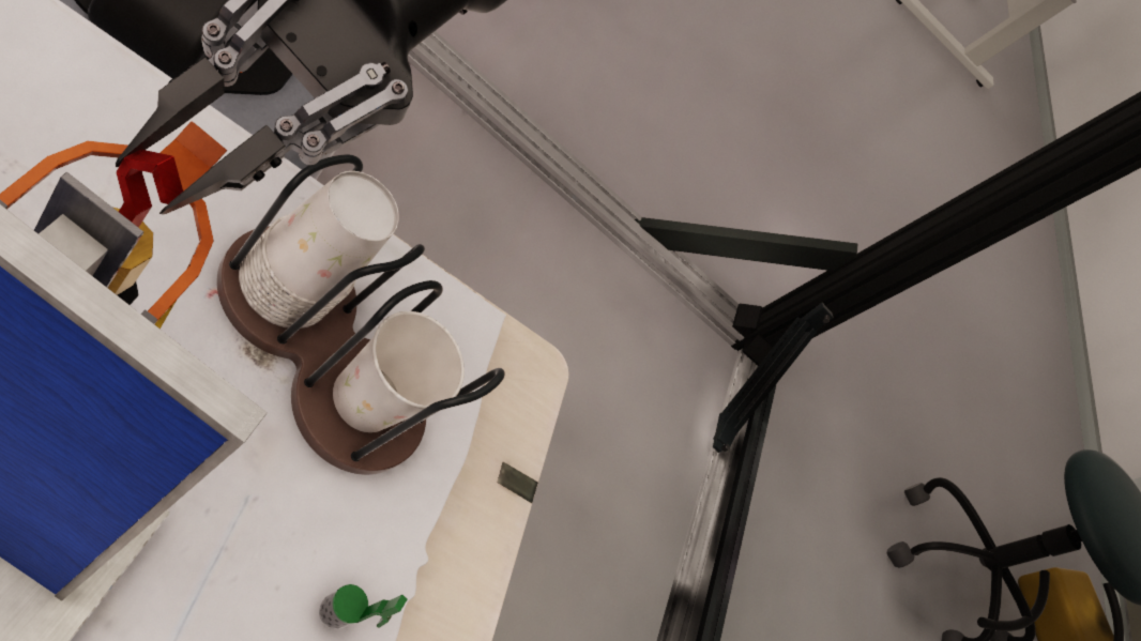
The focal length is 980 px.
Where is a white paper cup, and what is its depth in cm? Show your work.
Pixel: (416, 379)
Edge pixels: (333, 397), (455, 340)
Apparent size = √((455 - 333)² + (397 - 340)²) = 135 px
Actual size ≈ 9.9 cm
Depth = focal length × actual size / apparent size = 980 × 9.9 / 135 = 71.9 cm
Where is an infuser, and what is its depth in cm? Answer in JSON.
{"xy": [358, 610], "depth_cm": 64.2}
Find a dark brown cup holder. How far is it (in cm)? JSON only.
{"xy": [313, 412], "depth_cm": 70.4}
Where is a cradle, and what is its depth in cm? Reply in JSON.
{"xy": [104, 215], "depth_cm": 38.6}
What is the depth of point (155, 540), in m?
0.612
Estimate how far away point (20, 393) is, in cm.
40.1
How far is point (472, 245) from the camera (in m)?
1.792
